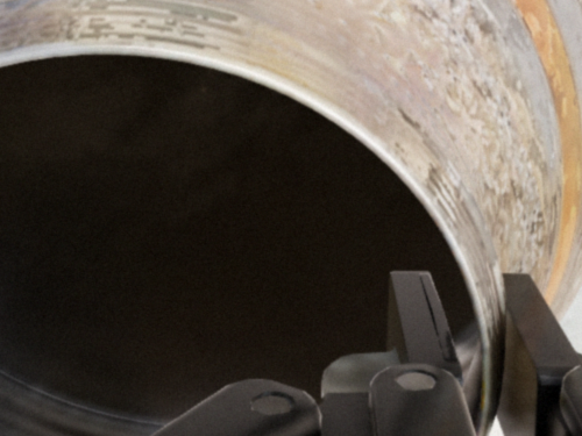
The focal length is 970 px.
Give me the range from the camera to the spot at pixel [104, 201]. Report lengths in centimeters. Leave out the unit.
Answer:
32.0
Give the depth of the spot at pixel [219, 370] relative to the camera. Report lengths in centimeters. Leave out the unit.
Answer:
34.6
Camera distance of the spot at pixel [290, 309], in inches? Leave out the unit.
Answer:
13.3
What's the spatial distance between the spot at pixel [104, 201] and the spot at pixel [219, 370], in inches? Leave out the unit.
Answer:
2.9
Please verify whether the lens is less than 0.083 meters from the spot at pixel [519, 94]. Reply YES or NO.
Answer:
NO
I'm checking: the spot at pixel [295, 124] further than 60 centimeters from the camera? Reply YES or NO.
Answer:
NO
